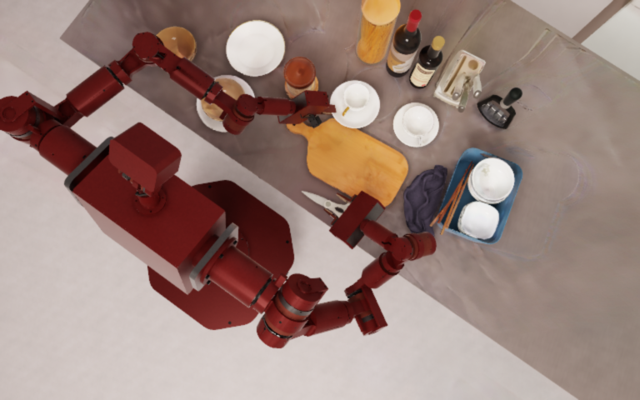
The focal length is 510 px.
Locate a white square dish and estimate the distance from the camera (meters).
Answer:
(477, 224), 1.444 meters

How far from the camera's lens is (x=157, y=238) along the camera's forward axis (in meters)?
1.086

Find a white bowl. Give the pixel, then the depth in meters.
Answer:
[491,171], 1.429 meters

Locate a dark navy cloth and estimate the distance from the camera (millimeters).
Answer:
(426,184), 1510 millimeters

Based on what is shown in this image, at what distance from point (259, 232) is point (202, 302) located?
377 mm

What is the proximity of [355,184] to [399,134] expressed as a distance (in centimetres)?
20.2

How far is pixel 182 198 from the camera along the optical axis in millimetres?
1126

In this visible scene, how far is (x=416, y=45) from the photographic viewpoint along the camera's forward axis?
134.2cm

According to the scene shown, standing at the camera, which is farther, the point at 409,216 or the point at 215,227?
the point at 409,216

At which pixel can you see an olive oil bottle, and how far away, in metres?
(416, 78), 1.481 metres

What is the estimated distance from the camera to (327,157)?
150.8 cm

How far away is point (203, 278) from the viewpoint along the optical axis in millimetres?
1136

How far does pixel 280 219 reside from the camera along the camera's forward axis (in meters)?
2.178

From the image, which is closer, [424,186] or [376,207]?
[376,207]

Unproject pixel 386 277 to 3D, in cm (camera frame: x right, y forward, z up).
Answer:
(17.1, 131.9, -19.9)

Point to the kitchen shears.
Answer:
[328, 204]

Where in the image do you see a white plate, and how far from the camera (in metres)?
(252,55), 1.549 metres

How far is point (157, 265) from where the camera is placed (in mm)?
1233

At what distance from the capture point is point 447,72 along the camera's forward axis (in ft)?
4.662

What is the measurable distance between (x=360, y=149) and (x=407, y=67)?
272 mm

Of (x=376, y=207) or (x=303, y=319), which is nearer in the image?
(x=303, y=319)

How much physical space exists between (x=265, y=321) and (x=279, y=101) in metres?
0.565

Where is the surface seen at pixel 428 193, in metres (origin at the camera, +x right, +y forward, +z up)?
(0.321, 1.506, 0.018)
